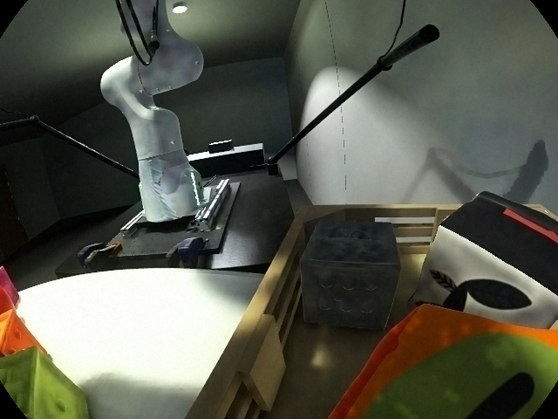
the dark grey block located at <351, 257> distance to camera (cm):
12.1
d(the dark grey block located at <351, 257>, the spot at pixel <230, 325>) (cm):
9.9
measured distance the spot at pixel <224, 368> to the spot at pixel <130, 334> (cm):
12.7
distance the spot at pixel <249, 371> to the spot at pixel <166, 288> (cm):
16.1
real distance the spot at pixel <464, 126> to the spot at pixel <455, 150> (cm):
8.5
estimated depth of the spot at pixel <230, 325> (cm):
14.7
the spot at pixel <130, 334> camera range (cm):
13.4
farther from camera (the spot at pixel <455, 150> vs the spot at pixel <224, 368>):
spot at pixel <455, 150>
